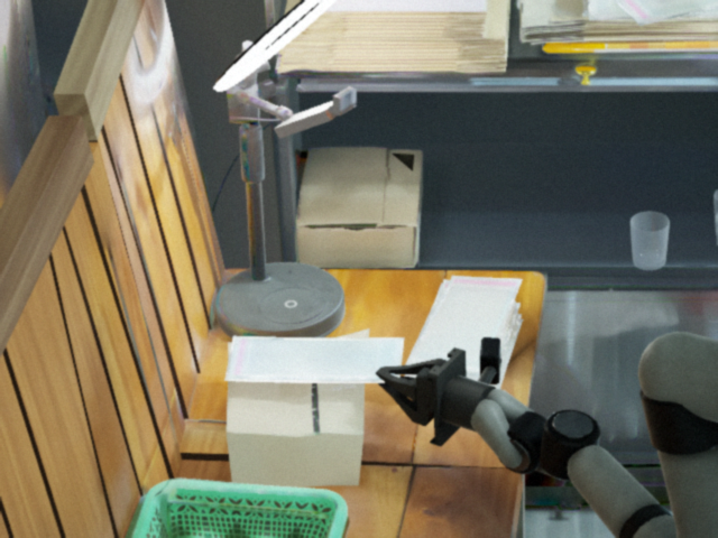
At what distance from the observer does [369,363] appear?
3390 mm

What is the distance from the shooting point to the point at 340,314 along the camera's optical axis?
3643 mm

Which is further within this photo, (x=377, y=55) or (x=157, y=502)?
(x=377, y=55)

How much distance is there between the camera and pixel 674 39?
3603 mm

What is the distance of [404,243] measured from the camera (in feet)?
12.37

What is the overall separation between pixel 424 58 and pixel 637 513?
2.382ft

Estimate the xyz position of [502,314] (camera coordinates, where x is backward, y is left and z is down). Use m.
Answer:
(-3.556, -0.177, 0.056)

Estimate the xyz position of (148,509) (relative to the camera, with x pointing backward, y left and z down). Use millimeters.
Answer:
(-3229, 236, 270)

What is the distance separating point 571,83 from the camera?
3.61m

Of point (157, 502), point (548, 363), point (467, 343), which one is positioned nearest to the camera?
point (157, 502)

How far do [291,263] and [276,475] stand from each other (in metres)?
0.44

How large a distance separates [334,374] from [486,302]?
29.0 cm

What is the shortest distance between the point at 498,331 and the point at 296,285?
11.69 inches

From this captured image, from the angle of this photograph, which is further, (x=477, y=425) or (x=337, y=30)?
(x=337, y=30)

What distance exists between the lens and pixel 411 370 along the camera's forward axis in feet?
11.03

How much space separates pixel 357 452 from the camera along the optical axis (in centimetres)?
334.7

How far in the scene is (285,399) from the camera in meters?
3.40
